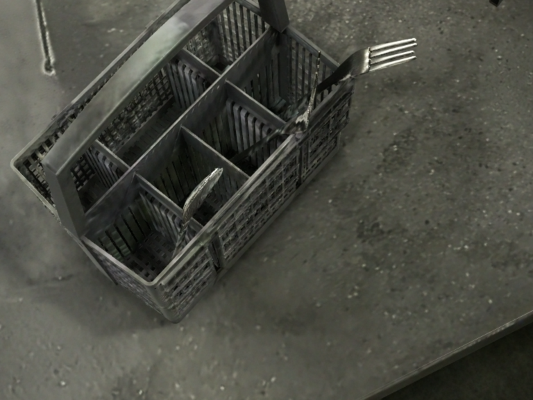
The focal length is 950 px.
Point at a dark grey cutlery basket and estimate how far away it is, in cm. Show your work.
Location: (239, 106)
Edges: (84, 252), (296, 29)
Apparent span = sqrt((296 - 84)**2 + (252 - 29)**2) = 308 px
Real span ~ 23.8 cm
Depth = focal length * real span / apparent span = 950 * 23.8 / 308 = 73.4 cm
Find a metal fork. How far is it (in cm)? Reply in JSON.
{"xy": [347, 71], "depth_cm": 68.4}
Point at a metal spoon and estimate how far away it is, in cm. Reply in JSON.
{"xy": [206, 183], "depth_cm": 64.6}
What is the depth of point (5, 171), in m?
0.829
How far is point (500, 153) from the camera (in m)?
0.787
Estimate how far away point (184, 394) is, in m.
0.736
